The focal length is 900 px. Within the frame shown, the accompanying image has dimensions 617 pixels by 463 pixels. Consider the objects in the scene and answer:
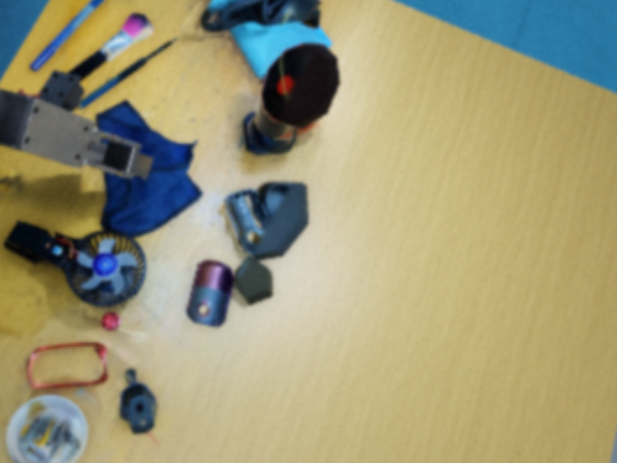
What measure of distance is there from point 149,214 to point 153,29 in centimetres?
22.0

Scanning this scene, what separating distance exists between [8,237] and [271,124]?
279 mm

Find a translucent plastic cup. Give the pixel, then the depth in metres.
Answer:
[60, 419], 0.822 metres

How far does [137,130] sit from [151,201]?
0.272 ft

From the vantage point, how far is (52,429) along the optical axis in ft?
2.685

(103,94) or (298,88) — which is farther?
(103,94)

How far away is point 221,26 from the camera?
0.953m

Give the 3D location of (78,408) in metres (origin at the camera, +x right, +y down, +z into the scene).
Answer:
(-0.204, 0.156, 0.799)

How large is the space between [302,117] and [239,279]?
170 mm

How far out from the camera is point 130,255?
85.2 centimetres

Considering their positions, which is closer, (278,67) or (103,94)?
(278,67)

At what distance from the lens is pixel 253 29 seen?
984mm

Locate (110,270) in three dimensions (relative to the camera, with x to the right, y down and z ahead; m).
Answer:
(-0.186, 0.036, 0.841)

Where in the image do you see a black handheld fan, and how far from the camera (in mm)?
[60,248], 859 mm

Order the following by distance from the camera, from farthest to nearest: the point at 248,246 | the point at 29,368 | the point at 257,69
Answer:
the point at 257,69 → the point at 248,246 → the point at 29,368

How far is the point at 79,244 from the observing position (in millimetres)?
857

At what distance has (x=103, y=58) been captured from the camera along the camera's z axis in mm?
954

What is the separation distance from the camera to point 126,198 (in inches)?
35.59

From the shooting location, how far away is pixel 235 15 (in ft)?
3.129
